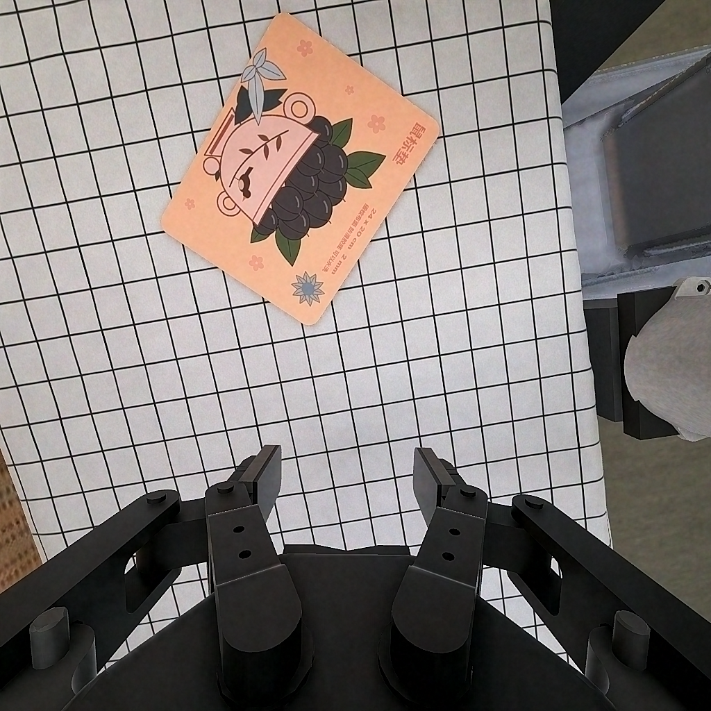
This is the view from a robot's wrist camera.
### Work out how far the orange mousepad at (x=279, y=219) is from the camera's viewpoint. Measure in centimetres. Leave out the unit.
35.6

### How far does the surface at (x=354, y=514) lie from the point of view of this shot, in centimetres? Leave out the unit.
40.3

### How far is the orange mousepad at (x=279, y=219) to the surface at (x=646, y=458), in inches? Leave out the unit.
59.7

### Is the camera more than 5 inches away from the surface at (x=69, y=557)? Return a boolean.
false

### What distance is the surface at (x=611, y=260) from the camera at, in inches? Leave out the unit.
20.5

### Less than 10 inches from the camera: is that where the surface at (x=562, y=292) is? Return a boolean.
false

